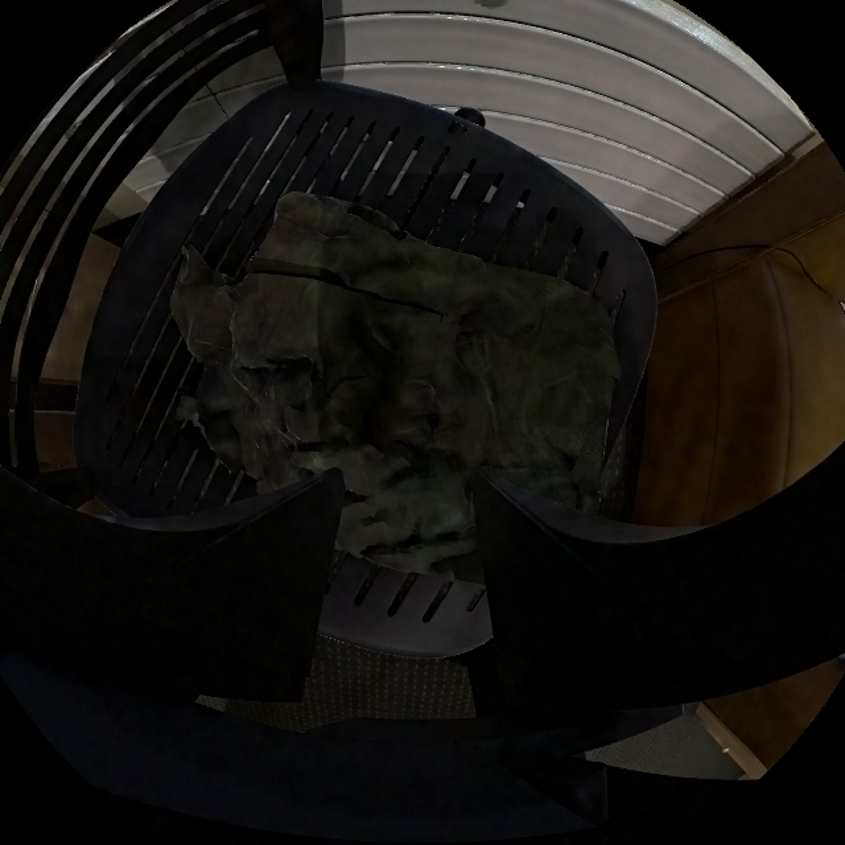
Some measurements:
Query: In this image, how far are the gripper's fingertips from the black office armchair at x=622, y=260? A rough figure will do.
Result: 0.24 m
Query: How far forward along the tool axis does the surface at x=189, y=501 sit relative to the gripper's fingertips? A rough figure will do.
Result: 0.05 m
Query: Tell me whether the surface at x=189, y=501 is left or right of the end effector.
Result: left
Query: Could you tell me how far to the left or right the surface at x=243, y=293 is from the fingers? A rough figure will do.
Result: 0.09 m left
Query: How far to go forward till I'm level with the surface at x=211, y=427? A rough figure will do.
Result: 0.08 m
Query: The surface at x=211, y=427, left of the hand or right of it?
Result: left
